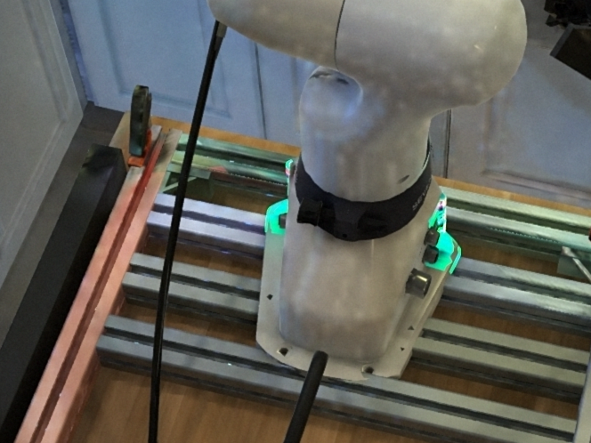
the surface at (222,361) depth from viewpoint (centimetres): 138
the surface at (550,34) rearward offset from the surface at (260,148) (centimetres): 24
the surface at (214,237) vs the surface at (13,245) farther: surface at (13,245)
